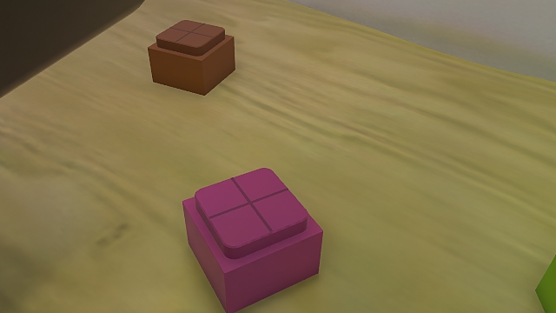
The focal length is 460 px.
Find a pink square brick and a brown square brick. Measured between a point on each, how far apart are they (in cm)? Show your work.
Pink square brick: pixel (238, 231), depth ≈ 12.8 cm
Brown square brick: pixel (195, 49), depth ≈ 22.2 cm
Gap in the image plane ≈ 7.7 cm
Depth gap = 22.2 - 12.8 = 9.4 cm
Straight-line distance = √(gap in the image plane² + depth gap²) = √(7.7² + 9.4²) = 12.2 cm
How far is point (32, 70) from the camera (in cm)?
3.4
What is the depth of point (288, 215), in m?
0.133
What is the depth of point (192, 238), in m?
0.147
